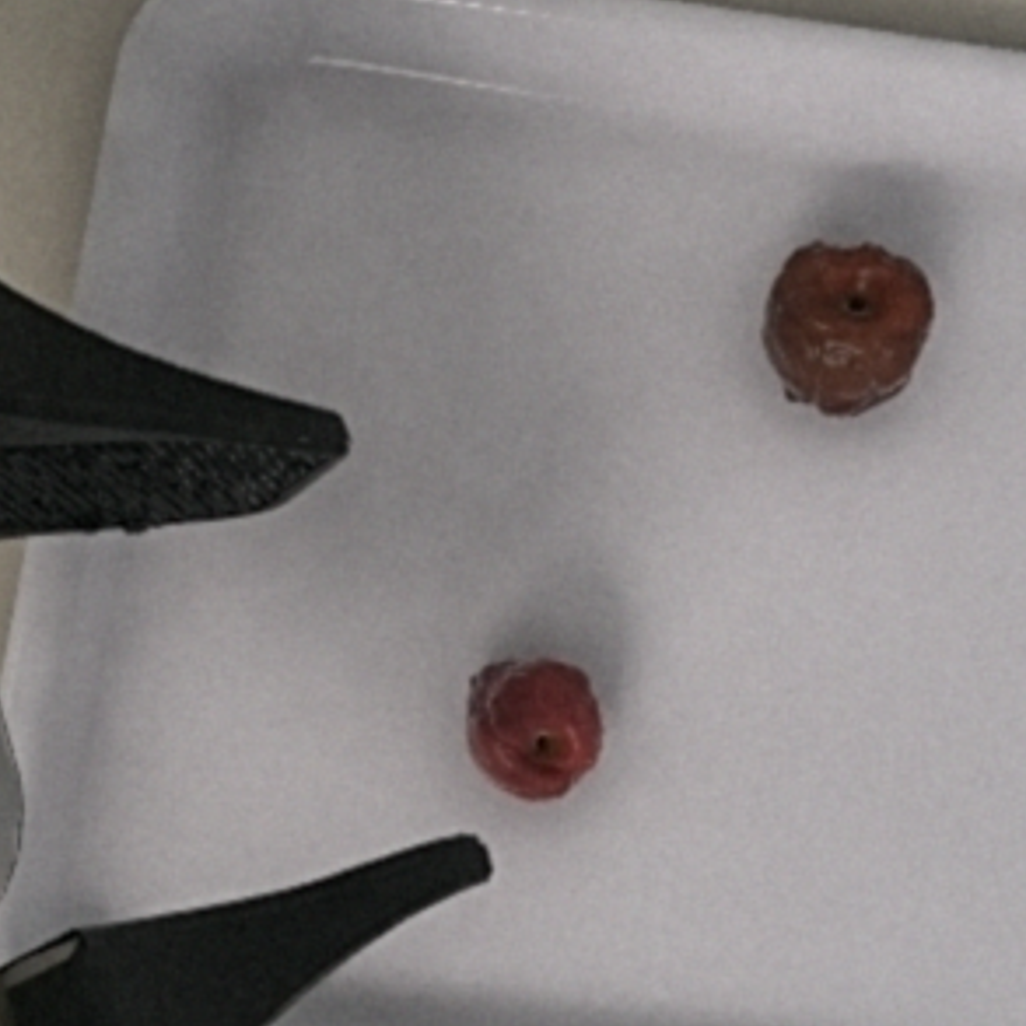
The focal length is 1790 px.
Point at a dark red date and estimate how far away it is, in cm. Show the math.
Location: (856, 355)
Endpoints: (812, 406), (876, 245)
Size in pixels = √((876 − 812)² + (406 − 245)²) = 173 px
True size ≈ 2.8 cm
Distance = focal length × true size ÷ size in pixels = 1790 × 2.8 ÷ 173 = 29.0 cm
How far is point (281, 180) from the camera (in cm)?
30.8
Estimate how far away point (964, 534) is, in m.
0.303
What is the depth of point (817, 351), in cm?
28.6
